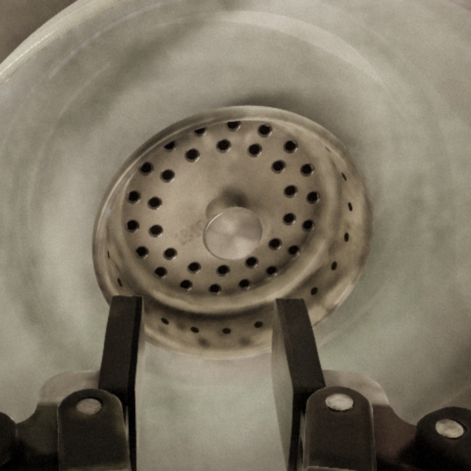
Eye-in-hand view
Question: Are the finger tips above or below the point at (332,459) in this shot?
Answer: above

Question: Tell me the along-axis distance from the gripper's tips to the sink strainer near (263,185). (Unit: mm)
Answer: 66 millimeters

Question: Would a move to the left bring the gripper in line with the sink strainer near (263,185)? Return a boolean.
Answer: false

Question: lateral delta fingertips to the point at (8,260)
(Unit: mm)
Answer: left: 60 millimeters

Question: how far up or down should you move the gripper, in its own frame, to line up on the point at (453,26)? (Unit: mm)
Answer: up: 67 millimeters

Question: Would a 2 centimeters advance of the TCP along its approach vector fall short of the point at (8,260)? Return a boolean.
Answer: true

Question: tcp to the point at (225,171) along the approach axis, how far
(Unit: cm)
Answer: 6.4 centimeters

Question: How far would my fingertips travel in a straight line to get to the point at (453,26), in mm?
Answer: 92 millimeters

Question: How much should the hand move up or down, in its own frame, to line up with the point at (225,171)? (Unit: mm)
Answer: up: 17 millimeters

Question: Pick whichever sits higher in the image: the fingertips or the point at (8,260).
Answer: the point at (8,260)

